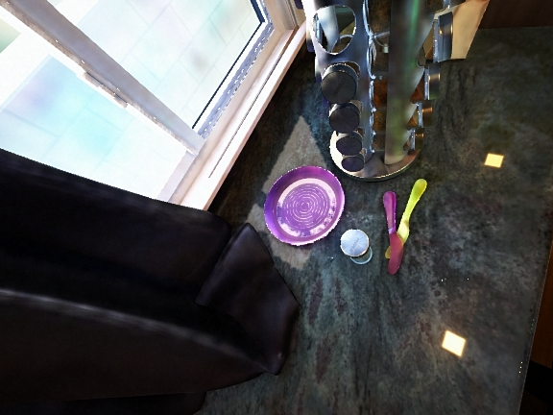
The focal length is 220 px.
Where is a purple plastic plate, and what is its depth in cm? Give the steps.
Position in the image: (311, 215)
Edges: (274, 235), (333, 175)
Span in the image = √((333 - 274)² + (235 - 175)²) = 84 px
Actual span ≈ 18.5 cm
Depth = focal length · actual span / span in the image = 220 · 18.5 / 84 = 48.5 cm
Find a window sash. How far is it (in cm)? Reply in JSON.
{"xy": [77, 44], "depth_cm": 31.1}
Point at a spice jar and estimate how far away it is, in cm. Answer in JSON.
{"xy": [424, 120], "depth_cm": 34.2}
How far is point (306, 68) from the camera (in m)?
0.682
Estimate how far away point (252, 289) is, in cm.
45.8
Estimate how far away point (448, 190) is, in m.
0.417
